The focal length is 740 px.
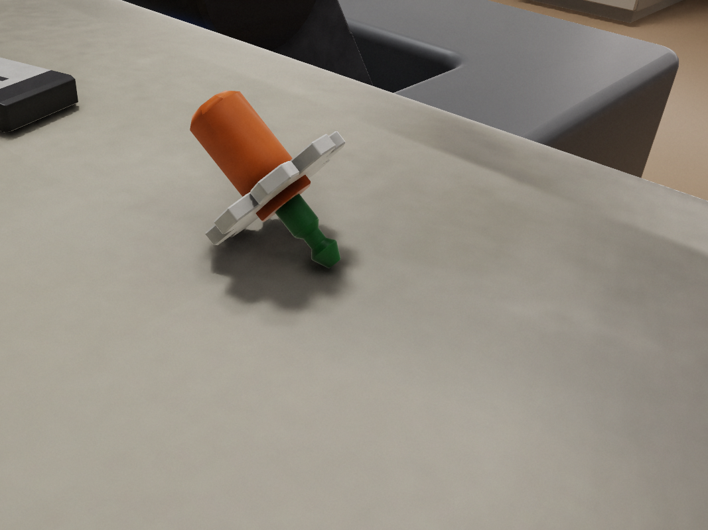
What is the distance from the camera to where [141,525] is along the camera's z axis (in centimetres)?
9.2

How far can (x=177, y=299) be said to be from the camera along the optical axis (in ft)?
0.43

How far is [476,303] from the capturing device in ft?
0.46

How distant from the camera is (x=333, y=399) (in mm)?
114

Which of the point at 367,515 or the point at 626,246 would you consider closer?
the point at 367,515

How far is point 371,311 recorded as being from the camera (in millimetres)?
134

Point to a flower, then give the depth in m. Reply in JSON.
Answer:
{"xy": [232, 142], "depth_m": 0.136}

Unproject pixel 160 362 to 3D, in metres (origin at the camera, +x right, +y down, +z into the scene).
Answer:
(-0.031, 0.016, 0.118)

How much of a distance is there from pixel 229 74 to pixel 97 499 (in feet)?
0.55

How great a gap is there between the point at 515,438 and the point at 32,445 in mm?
69

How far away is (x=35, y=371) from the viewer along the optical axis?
0.11 meters

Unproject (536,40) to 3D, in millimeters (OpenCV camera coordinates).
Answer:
(196, -243, 802)

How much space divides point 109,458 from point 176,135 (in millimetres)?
111

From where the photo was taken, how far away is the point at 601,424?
114 mm

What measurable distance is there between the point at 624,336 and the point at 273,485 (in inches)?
2.78

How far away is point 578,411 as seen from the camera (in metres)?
0.12

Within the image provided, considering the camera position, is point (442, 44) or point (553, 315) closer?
point (553, 315)

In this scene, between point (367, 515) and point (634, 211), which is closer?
point (367, 515)
